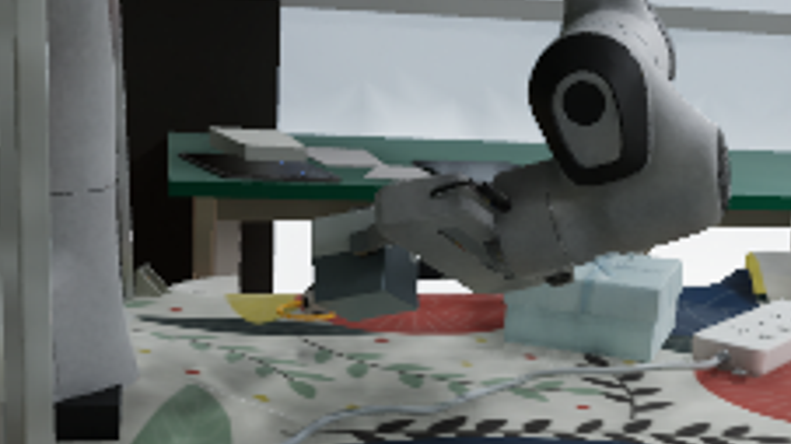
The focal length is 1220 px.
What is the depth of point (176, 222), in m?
2.542
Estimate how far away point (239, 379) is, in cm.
100.5
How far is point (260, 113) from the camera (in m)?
2.534
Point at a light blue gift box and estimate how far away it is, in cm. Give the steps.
Location: (586, 330)
Endpoints: (504, 335), (671, 331)
Size in pixels = √((671 - 504)² + (335 - 331)²) = 167 px
Real size ≈ 16.5 cm
Distance from the camera = focal length · real size / size in pixels = 1220 · 16.5 / 167 = 120.5 cm
